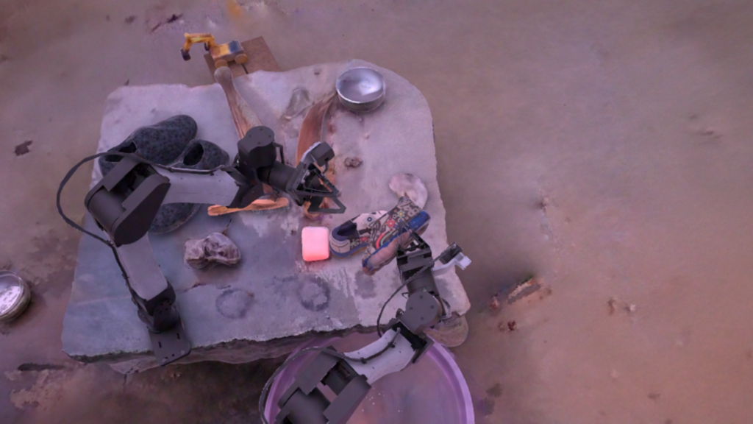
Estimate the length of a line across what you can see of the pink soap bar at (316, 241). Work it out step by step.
Real size: about 8.1 cm
Opposite edges: (316, 226), (316, 259)
Size in the image = 259 - 226 = 33 px
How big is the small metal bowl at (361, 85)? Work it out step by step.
Real size: about 14.2 cm
Opposite edges: (336, 89), (386, 89)
Size in the image = 386 - 336 = 50 px
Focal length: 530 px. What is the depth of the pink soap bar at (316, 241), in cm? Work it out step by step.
Depth = focal length * real size / size in the image = 530 * 8.1 / 33 = 130.1 cm
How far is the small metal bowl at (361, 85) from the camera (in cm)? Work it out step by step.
Depth = focal length * real size / size in the image = 530 * 14.2 / 50 = 150.5 cm
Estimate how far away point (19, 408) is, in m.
1.396
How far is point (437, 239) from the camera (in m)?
1.267
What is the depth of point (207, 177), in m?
0.966
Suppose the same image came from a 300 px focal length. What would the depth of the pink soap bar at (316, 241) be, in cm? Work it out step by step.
Depth = focal length * real size / size in the image = 300 * 8.1 / 33 = 73.6 cm
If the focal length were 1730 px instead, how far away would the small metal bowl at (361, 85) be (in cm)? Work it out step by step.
Depth = focal length * real size / size in the image = 1730 * 14.2 / 50 = 491.3 cm
